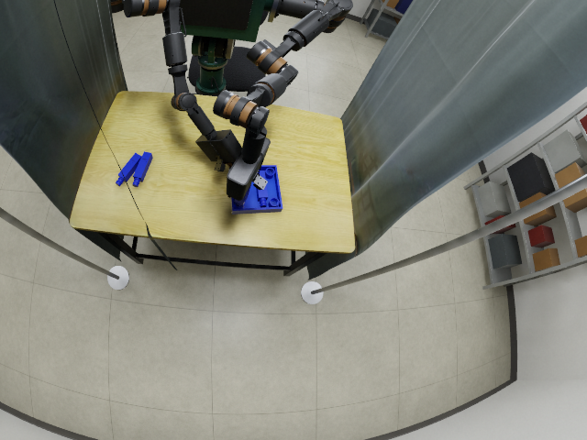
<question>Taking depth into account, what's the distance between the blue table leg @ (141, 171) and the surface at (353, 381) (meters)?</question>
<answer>about 1.584 m</answer>
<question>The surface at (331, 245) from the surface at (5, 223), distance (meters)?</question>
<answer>about 2.127 m</answer>
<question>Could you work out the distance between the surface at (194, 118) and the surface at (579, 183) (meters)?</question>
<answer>about 0.882 m</answer>
